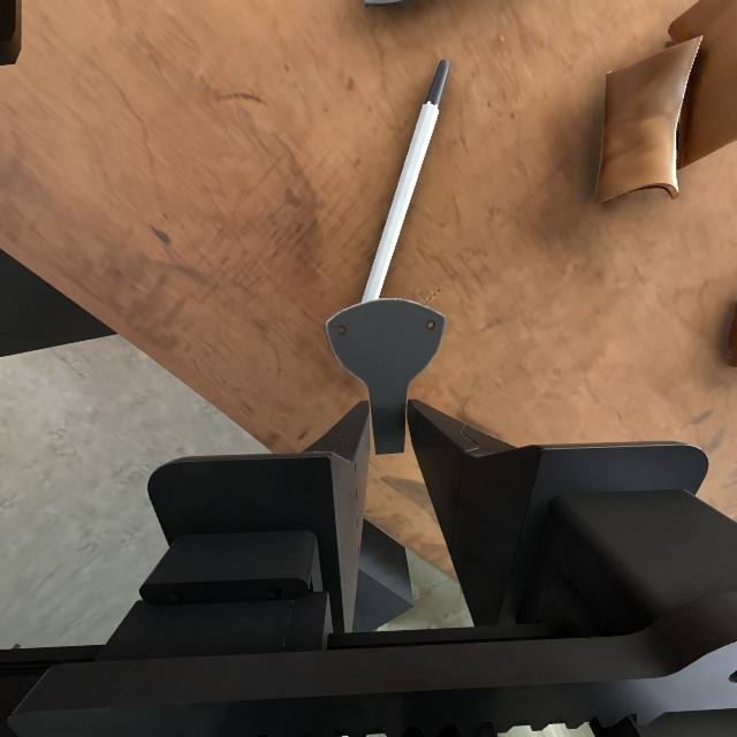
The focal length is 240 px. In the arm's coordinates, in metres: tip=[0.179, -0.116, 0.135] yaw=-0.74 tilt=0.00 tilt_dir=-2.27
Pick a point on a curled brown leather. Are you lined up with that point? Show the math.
Curled brown leather: at (644, 100)
Going straight down, the gripper lands at: (378, 374)
Gap right in the image ≈ 0.110 m
Gap up in the image ≈ 0.126 m
Image right, in the arm's axes = (cos(yaw), sin(yaw)) = (cos(-0.74), sin(-0.74)) = (0.738, -0.674)
Image up, in the arm's axes = (-sin(yaw), cos(yaw)) = (0.674, 0.738)
Move = gap right · image right + gap up · image up = 0.110 · (0.738, -0.674) + 0.126 · (0.674, 0.738) = (0.166, 0.019) m
New position = tip + move = (0.179, -0.116) + (0.166, 0.019) = (0.345, -0.097) m
Distance to move = √(0.166² + 0.019²) = 0.167 m
Lined up (within 0.02 m)? 0.167 ≥ 0.02, so no
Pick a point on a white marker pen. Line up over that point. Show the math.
White marker pen: at (396, 209)
Going straight down, the gripper lands at: (378, 374)
Gap right in the image ≈ 0.008 m
Gap up in the image ≈ 0.092 m
Image right, in the arm's axes = (cos(yaw), sin(yaw)) = (cos(-0.74), sin(-0.74)) = (0.738, -0.674)
Image up, in the arm's axes = (-sin(yaw), cos(yaw)) = (0.674, 0.738)
Move = gap right · image right + gap up · image up = 0.008 · (0.738, -0.674) + 0.092 · (0.674, 0.738) = (0.068, 0.063) m
New position = tip + move = (0.179, -0.116) + (0.068, 0.063) = (0.247, -0.053) m
Distance to move = √(0.068² + 0.063²) = 0.093 m
Lined up before moving (within 0.02 m)? 0.093 ≥ 0.02, so no
